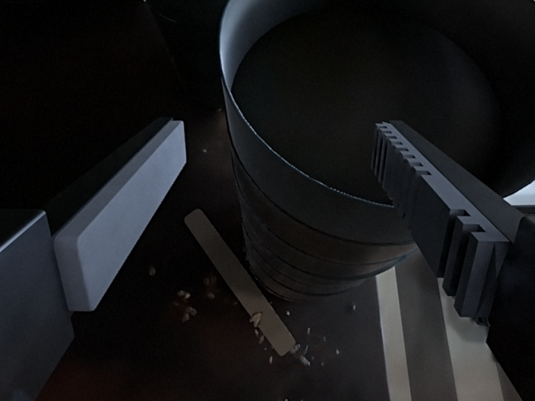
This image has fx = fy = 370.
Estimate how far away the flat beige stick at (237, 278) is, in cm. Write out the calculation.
Physical span ≈ 22.4 cm
Endpoints: (191, 212), (288, 350)
Apparent span = √((288 − 191)² + (350 − 212)²) = 169 px
Distance from the camera = focal length × physical span / apparent span = 370 × 22.4 / 169 = 49.0 cm
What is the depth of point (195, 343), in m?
0.47
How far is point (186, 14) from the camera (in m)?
0.41
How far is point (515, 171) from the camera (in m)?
0.17
